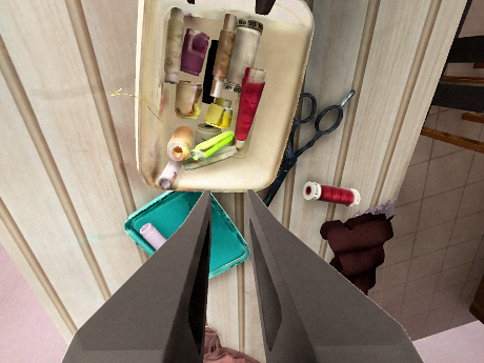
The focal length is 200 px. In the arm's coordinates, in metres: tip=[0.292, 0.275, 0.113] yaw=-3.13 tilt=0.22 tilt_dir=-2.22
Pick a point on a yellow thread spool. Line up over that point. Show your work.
Yellow thread spool: pixel (223, 120)
Going straight down, the gripper lands at: (217, 156)
Gap right in the image ≈ 0.007 m
Gap up in the image ≈ 0.027 m
Image right, in the arm's axes = (cos(yaw), sin(yaw)) = (cos(-3.13), sin(-3.13)) = (-1.000, -0.012)
Image up, in the arm's axes = (-sin(yaw), cos(yaw)) = (0.012, -1.000)
Move = gap right × image right + gap up × image up = 0.007 × (-1.000, -0.012) + 0.027 × (0.012, -1.000) = (-0.007, -0.027) m
Target = tip + move = (0.292, 0.275) + (-0.007, -0.027) = (0.285, 0.248) m
Distance to move = √((-0.007)² + (-0.027)²) = 0.028 m
Already lined up (within 0.02 m)? 0.028 ≥ 0.02, so no
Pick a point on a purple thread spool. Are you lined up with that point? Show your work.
Purple thread spool: pixel (189, 62)
Going straight down, the gripper lands at: (217, 156)
Gap right in the image ≈ -0.015 m
Gap up in the image ≈ 0.069 m
Image right, in the arm's axes = (cos(yaw), sin(yaw)) = (cos(-3.13), sin(-3.13)) = (-1.000, -0.012)
Image up, in the arm's axes = (-sin(yaw), cos(yaw)) = (0.012, -1.000)
Move = gap right × image right + gap up × image up = -0.015 × (-1.000, -0.012) + 0.069 × (0.012, -1.000) = (0.016, -0.069) m
Target = tip + move = (0.292, 0.275) + (0.016, -0.069) = (0.308, 0.206) m
Distance to move = √(0.016² + (-0.069)²) = 0.071 m
Lined up (within 0.02 m)? 0.071 ≥ 0.02, so no
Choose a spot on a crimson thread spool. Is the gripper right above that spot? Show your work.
Crimson thread spool: pixel (249, 107)
Going straight down, the gripper lands at: (217, 156)
Gap right in the image ≈ 0.025 m
Gap up in the image ≈ 0.038 m
Image right, in the arm's axes = (cos(yaw), sin(yaw)) = (cos(-3.13), sin(-3.13)) = (-1.000, -0.012)
Image up, in the arm's axes = (-sin(yaw), cos(yaw)) = (0.012, -1.000)
Move = gap right × image right + gap up × image up = 0.025 × (-1.000, -0.012) + 0.038 × (0.012, -1.000) = (-0.025, -0.038) m
Target = tip + move = (0.292, 0.275) + (-0.025, -0.038) = (0.267, 0.237) m
Distance to move = √((-0.025)² + (-0.038)²) = 0.045 m
Lined up (within 0.02 m)? 0.045 ≥ 0.02, so no
